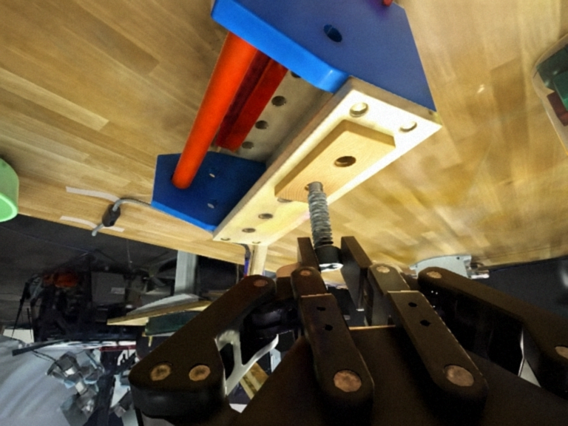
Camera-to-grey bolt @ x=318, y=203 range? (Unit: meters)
0.180

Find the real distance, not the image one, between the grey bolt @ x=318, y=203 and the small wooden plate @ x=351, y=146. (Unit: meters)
0.040

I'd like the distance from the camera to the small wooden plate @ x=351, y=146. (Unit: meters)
0.186

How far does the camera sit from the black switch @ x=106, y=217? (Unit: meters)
0.535

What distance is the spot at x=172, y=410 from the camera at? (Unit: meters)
0.076

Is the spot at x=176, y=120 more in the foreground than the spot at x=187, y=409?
Nope

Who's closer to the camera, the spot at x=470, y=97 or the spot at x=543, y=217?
spot at x=470, y=97

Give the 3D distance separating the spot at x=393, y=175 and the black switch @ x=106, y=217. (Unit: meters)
0.476

